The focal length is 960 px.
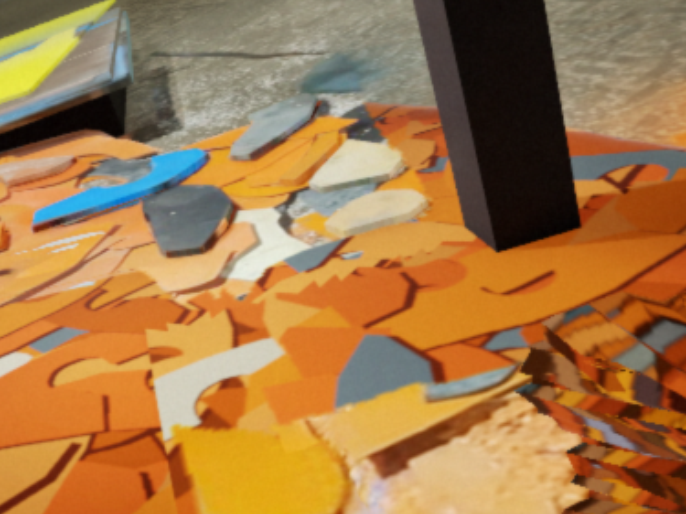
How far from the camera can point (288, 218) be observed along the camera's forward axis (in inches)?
24.93

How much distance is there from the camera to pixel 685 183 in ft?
1.76

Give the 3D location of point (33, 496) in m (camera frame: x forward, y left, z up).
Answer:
(0.378, 0.128, -0.100)

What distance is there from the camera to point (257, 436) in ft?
1.28

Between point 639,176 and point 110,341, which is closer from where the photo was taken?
point 110,341

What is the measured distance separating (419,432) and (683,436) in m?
0.10

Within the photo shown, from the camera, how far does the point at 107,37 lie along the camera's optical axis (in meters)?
1.05

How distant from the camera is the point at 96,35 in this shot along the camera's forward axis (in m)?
1.08

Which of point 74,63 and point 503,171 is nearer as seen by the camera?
point 503,171

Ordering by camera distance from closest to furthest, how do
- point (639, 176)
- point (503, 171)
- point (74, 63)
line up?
point (503, 171), point (639, 176), point (74, 63)

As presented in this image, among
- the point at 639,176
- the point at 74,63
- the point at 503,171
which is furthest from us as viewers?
the point at 74,63

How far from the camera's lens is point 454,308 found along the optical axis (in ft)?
1.51

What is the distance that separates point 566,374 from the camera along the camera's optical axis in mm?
408

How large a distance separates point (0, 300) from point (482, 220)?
11.78 inches

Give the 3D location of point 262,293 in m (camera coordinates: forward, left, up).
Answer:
(0.522, 0.044, -0.020)

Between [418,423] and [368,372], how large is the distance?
4.6 centimetres

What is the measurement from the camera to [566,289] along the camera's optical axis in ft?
1.50

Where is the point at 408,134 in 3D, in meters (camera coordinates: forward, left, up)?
(0.731, -0.046, 0.089)

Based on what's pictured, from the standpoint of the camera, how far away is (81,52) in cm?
102.1

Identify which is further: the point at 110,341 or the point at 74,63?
the point at 74,63

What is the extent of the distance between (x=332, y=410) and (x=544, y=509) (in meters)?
0.10

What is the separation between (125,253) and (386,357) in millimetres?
272

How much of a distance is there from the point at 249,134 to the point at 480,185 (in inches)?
14.25
